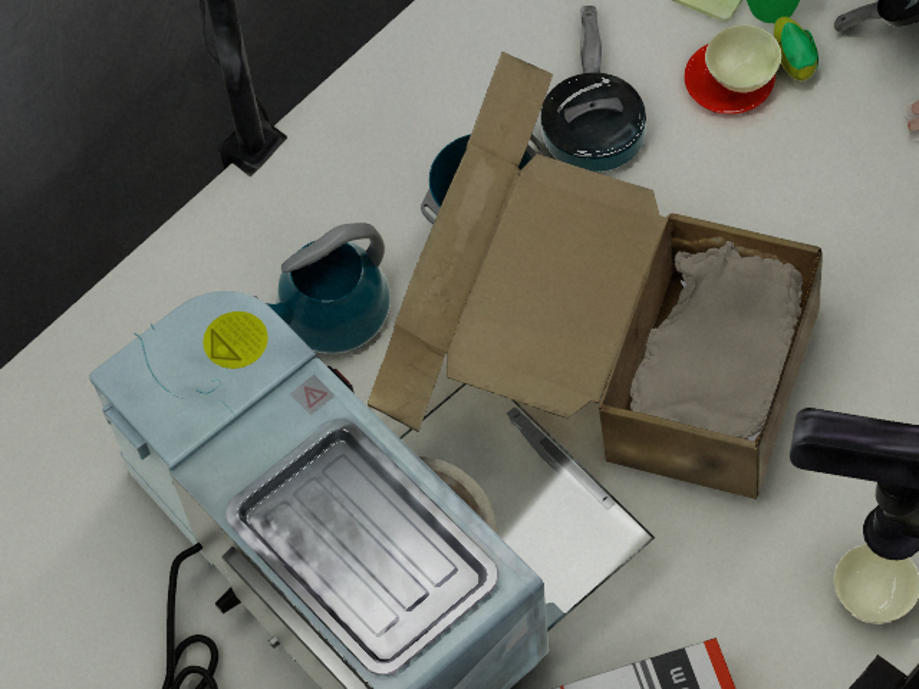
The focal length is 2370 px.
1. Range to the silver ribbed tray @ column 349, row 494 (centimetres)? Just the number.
216
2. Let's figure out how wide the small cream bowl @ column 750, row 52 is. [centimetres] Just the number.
8
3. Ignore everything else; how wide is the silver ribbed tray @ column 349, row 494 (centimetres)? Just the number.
15
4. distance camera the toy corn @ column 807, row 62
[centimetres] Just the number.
256
